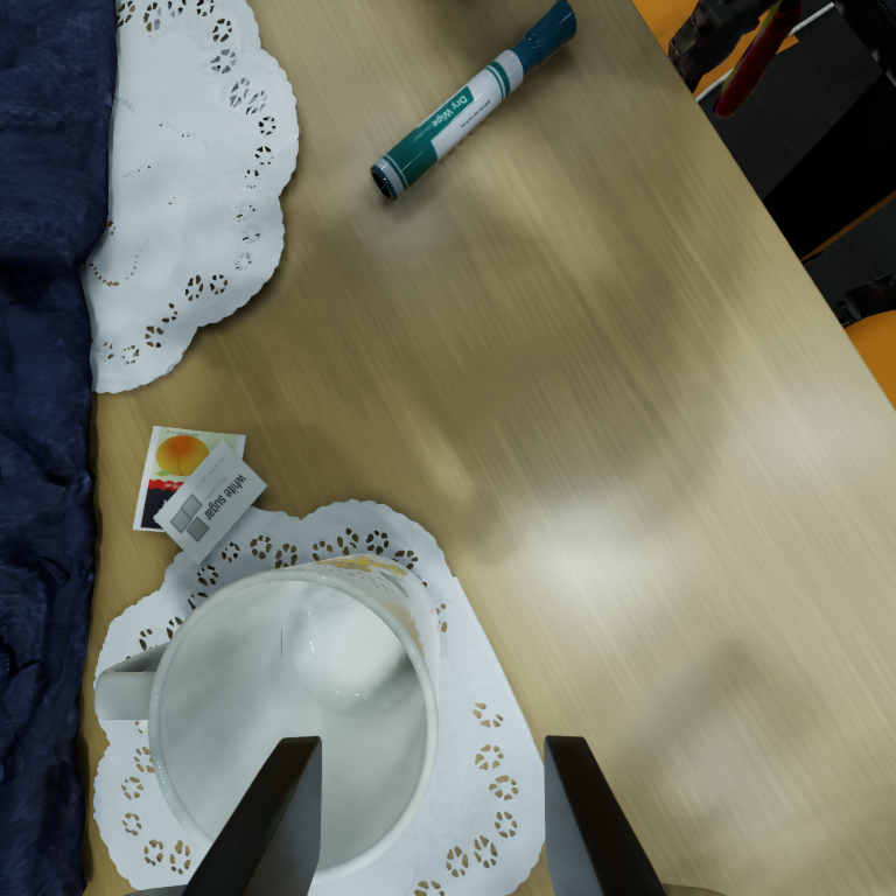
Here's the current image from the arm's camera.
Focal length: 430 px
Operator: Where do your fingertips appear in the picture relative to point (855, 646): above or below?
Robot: below
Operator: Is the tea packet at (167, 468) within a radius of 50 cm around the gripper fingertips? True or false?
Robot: true
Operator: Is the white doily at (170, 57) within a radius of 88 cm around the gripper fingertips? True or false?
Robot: true
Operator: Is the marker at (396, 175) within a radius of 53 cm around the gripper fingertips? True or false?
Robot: true
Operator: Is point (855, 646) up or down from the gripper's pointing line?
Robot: down
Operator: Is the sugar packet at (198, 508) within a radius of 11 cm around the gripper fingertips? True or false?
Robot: false
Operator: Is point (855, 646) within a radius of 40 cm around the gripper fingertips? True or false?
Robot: true
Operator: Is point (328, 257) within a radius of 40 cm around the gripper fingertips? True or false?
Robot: true
